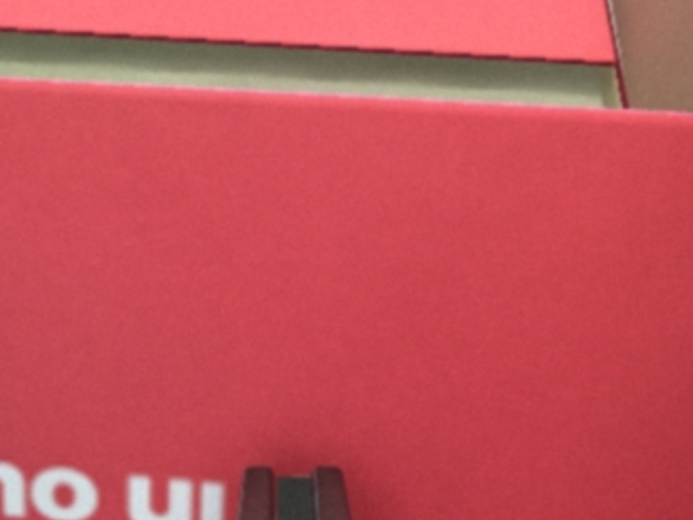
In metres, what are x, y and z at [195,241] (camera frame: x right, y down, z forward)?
(-0.020, -0.002, 0.131)

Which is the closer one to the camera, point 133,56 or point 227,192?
point 227,192

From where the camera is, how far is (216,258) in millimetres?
132

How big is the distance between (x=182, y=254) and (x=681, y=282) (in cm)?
6.5

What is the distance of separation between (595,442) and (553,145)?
1.63 inches

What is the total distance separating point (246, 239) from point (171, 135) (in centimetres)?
1.7

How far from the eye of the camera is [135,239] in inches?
5.17

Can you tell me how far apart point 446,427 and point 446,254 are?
25 millimetres

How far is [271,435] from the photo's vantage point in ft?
0.456

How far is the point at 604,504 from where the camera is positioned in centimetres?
14.1

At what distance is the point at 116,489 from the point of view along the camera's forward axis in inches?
5.58

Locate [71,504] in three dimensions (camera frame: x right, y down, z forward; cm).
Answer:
(-4.0, 3.5, 14.2)

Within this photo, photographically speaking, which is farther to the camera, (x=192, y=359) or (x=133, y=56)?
(x=133, y=56)

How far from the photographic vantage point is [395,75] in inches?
13.07

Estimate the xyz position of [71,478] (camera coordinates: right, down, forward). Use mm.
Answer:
(-40, 31, 141)

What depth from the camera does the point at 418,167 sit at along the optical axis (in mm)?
128

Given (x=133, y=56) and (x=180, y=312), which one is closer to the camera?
(x=180, y=312)

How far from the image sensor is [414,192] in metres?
0.129

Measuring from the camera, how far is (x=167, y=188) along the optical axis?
0.129m

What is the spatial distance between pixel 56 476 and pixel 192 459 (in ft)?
0.066
